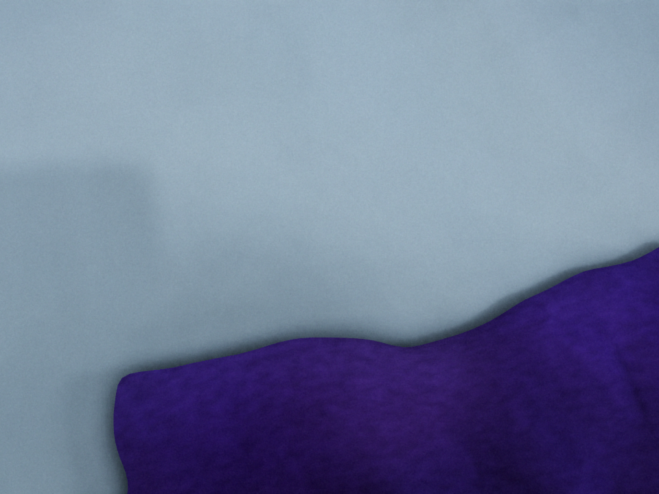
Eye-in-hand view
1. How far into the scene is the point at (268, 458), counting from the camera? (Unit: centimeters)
Looks like 18.2 cm.
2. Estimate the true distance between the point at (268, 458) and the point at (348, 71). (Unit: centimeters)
About 11.4 cm.
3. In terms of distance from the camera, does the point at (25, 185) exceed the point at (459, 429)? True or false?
True.
